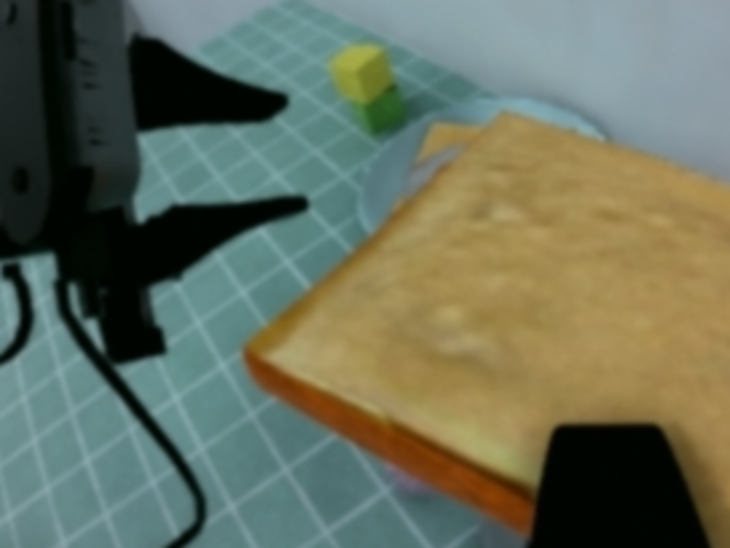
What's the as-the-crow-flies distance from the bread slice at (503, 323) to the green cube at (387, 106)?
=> 0.406 m
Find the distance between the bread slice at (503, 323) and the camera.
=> 0.129 m
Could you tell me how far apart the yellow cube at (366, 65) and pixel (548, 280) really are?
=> 0.376 m
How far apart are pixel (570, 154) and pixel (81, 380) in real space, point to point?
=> 0.398 m
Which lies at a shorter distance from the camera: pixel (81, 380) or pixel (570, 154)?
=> Pixel (570, 154)
